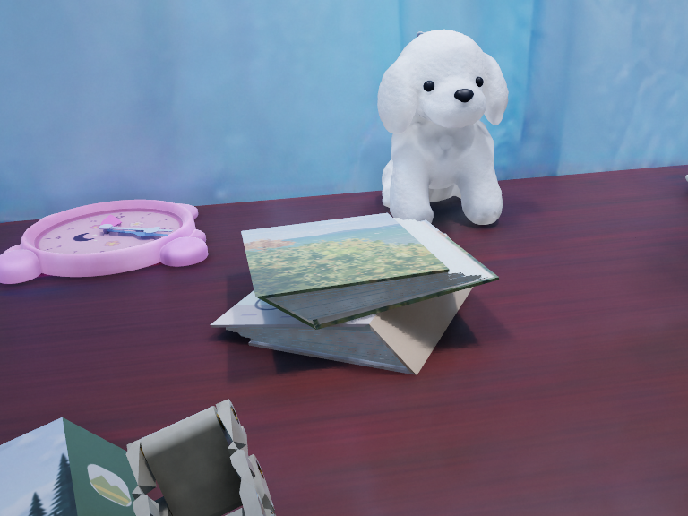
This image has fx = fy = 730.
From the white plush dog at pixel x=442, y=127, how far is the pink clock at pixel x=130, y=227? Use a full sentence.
Measured in 3D, the distance from the white plush dog at pixel x=442, y=127 to the pink clock at pixel x=130, y=227 is 34.3 cm.
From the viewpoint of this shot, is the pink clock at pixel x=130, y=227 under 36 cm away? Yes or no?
No
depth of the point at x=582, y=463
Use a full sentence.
In camera coordinates, the point at x=582, y=463 has a depth of 40.5 cm.
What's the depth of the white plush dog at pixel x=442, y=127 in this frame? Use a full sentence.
The z-distance from the camera to the white plush dog at pixel x=442, y=127 is 74.8 cm.
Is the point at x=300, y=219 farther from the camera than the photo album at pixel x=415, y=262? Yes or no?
Yes
